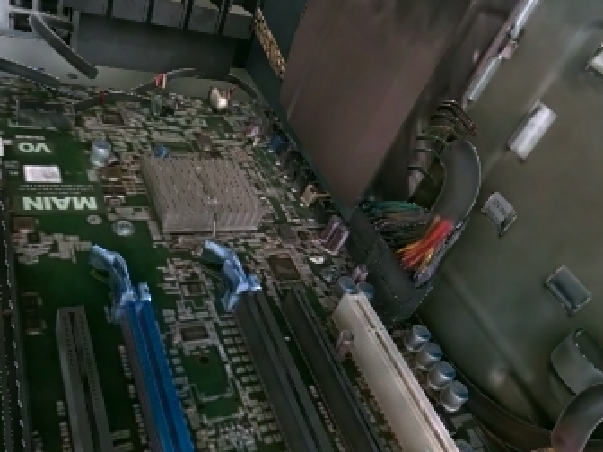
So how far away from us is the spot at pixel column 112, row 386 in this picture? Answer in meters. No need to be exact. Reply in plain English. It's 0.16 metres away.
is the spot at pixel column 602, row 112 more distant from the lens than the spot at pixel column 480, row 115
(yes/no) No.
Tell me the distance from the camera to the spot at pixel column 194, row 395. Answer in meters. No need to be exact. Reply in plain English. Depth: 0.17 metres.
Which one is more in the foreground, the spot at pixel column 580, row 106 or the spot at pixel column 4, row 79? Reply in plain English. Closer: the spot at pixel column 580, row 106
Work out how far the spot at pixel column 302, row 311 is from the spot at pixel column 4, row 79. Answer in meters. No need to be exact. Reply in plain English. About 0.19 metres.
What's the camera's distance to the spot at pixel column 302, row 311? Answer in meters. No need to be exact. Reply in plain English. 0.20 metres, roughly.
